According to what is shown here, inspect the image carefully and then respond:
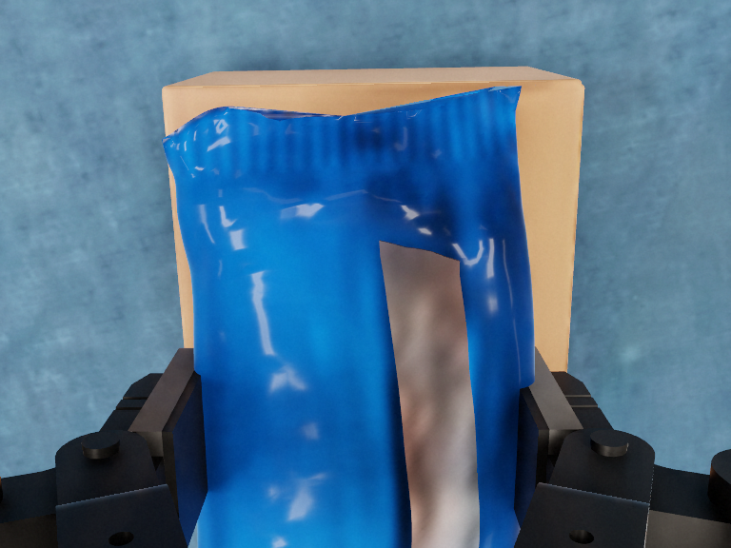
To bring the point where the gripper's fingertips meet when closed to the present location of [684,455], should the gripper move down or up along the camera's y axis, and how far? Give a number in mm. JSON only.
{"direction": "down", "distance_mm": 34}

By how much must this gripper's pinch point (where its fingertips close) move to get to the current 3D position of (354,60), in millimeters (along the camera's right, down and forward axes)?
(-2, -83, 71)

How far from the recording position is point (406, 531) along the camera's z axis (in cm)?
13.7

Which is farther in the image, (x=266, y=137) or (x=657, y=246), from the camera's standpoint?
(x=657, y=246)

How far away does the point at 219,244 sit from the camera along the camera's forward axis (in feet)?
0.413

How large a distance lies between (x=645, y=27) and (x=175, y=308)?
157 mm

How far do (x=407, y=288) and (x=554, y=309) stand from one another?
67 millimetres

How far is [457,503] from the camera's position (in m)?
0.133

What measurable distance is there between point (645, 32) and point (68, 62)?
0.159 m

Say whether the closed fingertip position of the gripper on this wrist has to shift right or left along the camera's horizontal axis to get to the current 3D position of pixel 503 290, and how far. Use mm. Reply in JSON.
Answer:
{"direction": "right", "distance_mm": 23}

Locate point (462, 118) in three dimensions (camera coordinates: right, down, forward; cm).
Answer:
(1.6, -2.6, 13.4)

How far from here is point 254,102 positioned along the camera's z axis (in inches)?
6.62

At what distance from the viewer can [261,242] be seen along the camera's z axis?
125 millimetres

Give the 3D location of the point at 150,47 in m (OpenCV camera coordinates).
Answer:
(-0.059, -0.062, 0.223)

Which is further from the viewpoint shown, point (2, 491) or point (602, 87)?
point (602, 87)

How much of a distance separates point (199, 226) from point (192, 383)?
0.027m

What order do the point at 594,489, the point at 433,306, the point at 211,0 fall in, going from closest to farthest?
the point at 594,489 → the point at 433,306 → the point at 211,0

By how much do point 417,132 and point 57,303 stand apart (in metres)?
0.155

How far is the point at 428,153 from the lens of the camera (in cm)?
13.1

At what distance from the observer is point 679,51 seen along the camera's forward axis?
0.731ft

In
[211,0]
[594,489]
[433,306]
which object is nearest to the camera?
[594,489]

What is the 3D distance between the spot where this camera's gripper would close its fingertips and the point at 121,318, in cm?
11.9

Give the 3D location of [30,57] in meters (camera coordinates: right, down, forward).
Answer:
(-0.092, -0.060, 0.224)

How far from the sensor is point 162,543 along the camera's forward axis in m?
0.081

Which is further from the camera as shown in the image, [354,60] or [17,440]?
[17,440]

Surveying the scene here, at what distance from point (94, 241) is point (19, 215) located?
2.3 cm

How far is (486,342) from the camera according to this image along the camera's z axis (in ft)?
0.419
